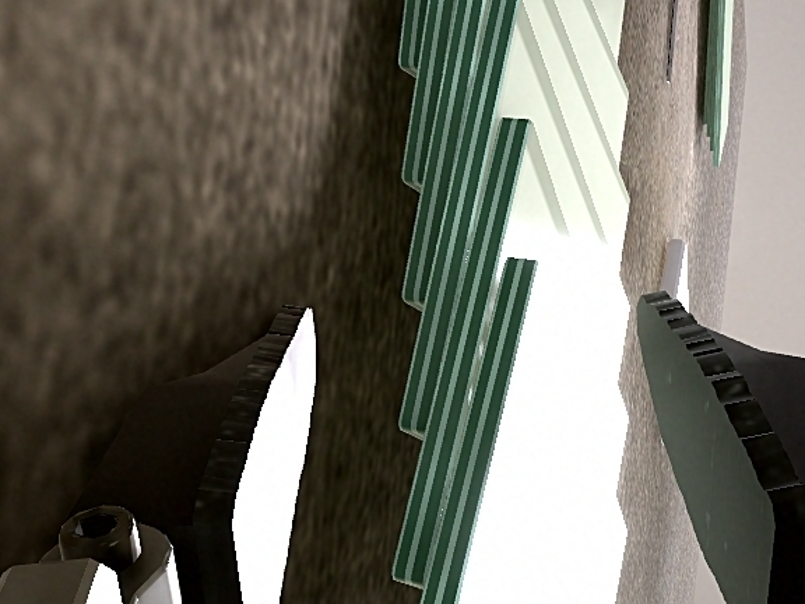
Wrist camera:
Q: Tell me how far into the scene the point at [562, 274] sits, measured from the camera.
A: ~165 millimeters
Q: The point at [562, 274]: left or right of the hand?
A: Right
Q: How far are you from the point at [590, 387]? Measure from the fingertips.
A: ~76 millimeters
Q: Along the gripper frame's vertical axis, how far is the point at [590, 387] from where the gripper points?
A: Down 38 millimeters
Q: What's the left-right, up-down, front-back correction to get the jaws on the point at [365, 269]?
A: Left 17 millimeters, up 0 millimeters, forward 27 millimeters
